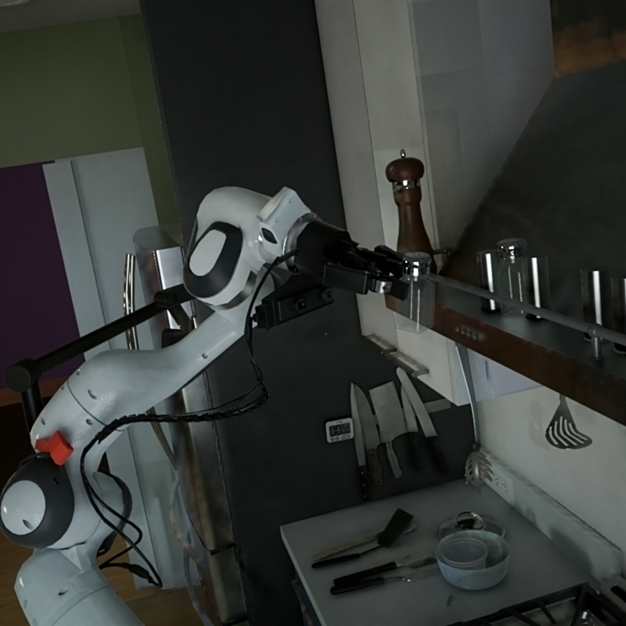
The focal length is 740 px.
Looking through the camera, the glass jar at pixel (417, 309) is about 0.9 m away.
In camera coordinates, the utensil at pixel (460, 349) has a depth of 1.4 m.
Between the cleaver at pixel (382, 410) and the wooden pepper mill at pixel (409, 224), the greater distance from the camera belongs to the cleaver.
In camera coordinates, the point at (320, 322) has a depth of 2.1 m.
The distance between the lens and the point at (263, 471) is 2.1 m.
